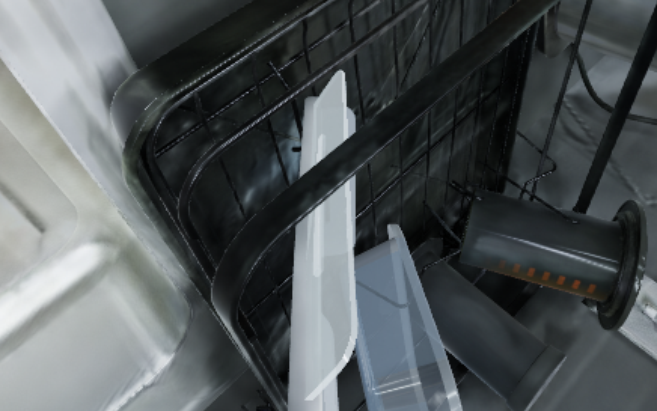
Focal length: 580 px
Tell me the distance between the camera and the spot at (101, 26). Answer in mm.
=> approximately 216mm
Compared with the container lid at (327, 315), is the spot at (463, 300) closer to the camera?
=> no
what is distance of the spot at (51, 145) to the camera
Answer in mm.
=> approximately 381mm
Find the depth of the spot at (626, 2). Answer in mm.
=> approximately 424mm
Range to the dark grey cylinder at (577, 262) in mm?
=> approximately 438mm
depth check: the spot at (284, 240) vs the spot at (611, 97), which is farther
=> the spot at (611, 97)
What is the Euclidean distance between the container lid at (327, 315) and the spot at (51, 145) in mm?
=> approximately 307mm
